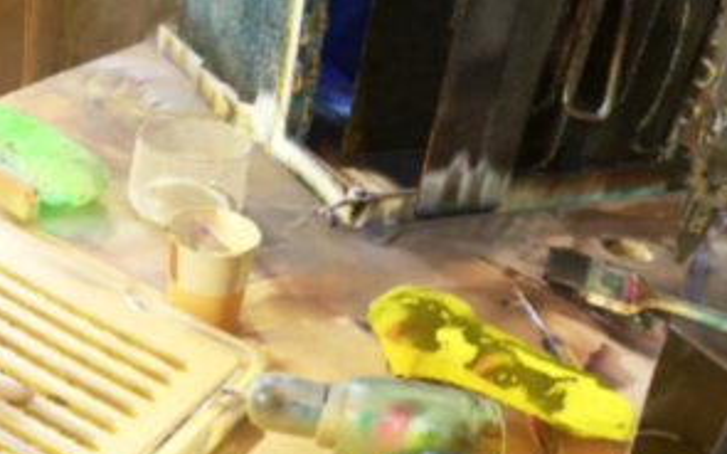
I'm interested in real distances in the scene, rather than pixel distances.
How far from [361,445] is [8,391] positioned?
22.6 centimetres

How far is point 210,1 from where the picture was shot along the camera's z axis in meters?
1.184

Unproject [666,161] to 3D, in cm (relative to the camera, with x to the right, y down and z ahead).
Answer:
(34.2, -7.6, 118.8)

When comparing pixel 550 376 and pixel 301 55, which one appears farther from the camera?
pixel 301 55

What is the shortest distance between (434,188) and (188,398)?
1.431ft

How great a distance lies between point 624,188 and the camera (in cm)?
117.5

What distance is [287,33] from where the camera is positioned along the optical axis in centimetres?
102.5

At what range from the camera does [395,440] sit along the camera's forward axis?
619 millimetres

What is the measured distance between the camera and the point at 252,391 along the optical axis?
0.633 meters

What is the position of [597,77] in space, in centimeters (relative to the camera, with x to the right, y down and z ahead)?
(25.3, -16.5, 112.6)

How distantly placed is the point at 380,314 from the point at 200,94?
559 mm

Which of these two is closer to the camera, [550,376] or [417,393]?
[417,393]

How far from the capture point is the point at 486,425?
0.631 meters

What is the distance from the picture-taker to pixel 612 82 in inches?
42.57

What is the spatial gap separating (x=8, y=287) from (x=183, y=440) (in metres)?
0.197

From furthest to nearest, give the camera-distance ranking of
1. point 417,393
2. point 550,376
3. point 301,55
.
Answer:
point 301,55, point 550,376, point 417,393

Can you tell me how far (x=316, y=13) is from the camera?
103.4 cm
